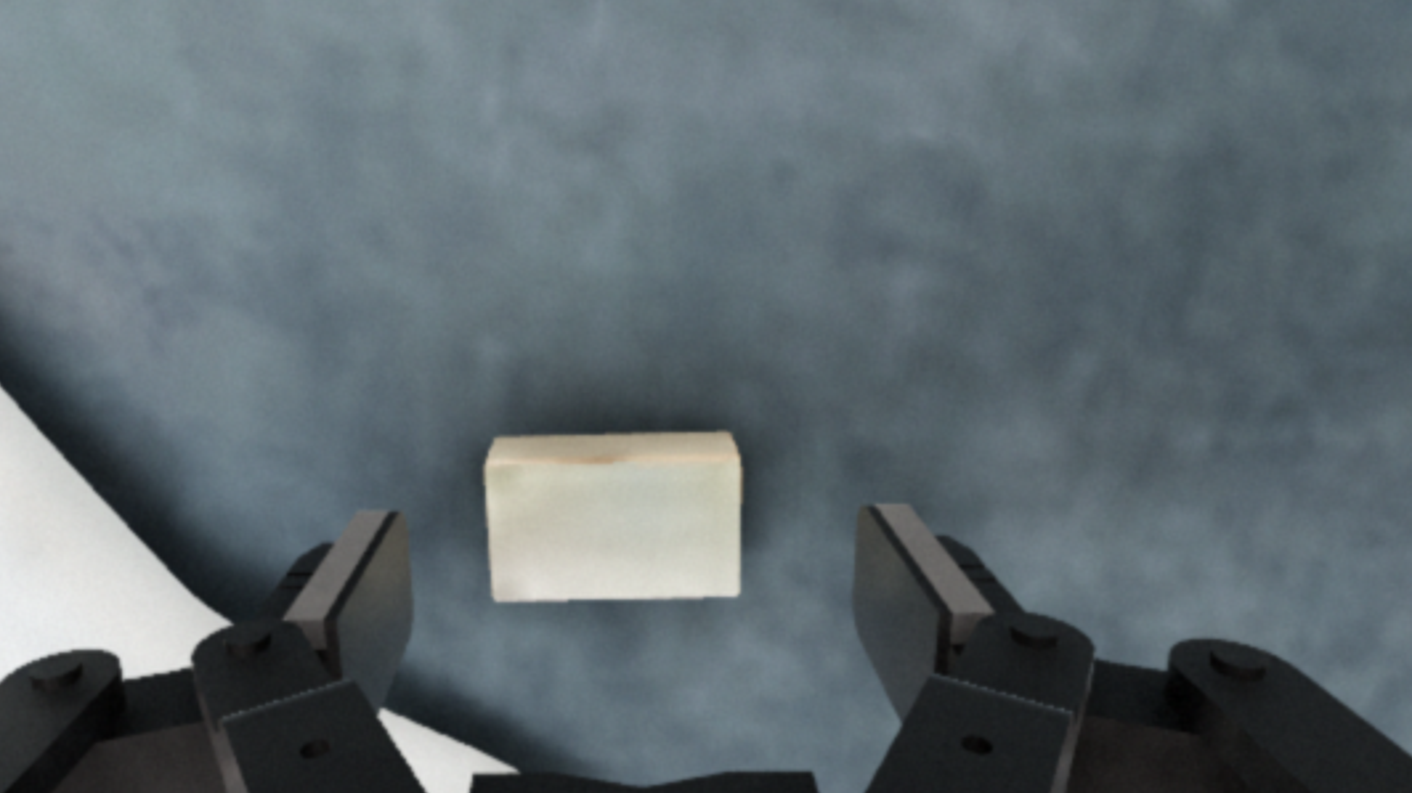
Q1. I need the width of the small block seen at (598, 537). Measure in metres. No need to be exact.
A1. 0.03

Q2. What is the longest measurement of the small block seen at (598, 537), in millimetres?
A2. 40

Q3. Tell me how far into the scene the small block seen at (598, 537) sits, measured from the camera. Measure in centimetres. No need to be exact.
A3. 15

